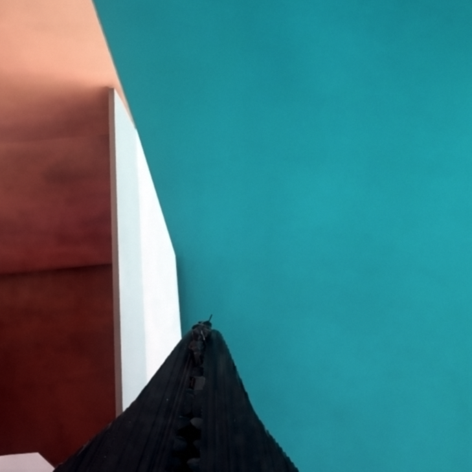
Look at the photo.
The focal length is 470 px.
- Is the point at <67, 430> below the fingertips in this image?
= Yes.
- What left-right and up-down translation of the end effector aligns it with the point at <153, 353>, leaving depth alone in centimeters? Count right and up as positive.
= [-2.6, -6.2]
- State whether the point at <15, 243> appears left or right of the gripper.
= left
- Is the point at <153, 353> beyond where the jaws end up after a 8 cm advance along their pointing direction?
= No.
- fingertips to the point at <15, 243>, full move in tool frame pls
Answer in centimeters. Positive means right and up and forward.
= [-14.0, -8.7, 18.7]
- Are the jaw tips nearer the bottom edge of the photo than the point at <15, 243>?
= Yes.
